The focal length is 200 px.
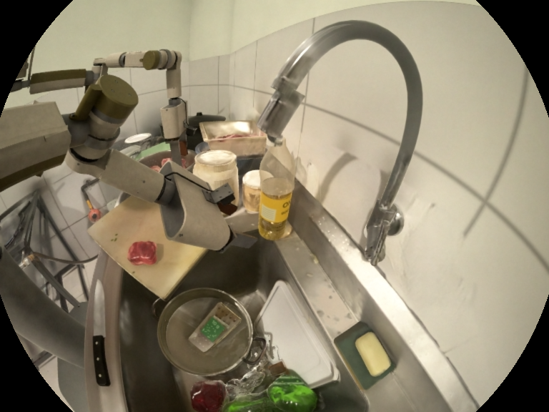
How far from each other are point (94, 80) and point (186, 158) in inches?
19.42

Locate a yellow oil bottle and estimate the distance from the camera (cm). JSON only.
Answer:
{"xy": [272, 219], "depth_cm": 42.1}

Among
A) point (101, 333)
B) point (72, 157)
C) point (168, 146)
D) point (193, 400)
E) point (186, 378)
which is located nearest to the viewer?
point (72, 157)

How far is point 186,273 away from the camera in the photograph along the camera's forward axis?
35.7 centimetres

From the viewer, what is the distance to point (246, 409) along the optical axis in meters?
0.263

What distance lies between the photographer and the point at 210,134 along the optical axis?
68.5cm

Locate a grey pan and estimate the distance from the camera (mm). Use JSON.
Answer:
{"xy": [182, 355], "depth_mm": 366}

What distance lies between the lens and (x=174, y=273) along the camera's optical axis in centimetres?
34.5

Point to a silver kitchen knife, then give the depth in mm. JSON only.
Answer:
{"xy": [97, 341], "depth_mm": 193}

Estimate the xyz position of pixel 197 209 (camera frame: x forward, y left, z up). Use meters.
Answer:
(0.242, 0.099, -0.004)

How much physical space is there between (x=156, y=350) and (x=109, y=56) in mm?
875

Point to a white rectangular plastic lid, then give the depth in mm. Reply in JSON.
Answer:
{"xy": [287, 330], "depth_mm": 401}

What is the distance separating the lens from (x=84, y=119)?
4.12 inches

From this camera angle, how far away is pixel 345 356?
238mm

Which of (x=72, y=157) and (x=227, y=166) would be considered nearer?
(x=72, y=157)

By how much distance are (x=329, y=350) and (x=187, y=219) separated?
324 millimetres

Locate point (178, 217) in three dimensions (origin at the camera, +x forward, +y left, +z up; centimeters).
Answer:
(21.9, 11.6, -1.3)

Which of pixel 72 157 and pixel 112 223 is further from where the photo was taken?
pixel 112 223

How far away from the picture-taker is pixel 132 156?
831mm

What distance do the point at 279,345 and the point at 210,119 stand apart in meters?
1.062

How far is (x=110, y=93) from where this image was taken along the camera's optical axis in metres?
0.107
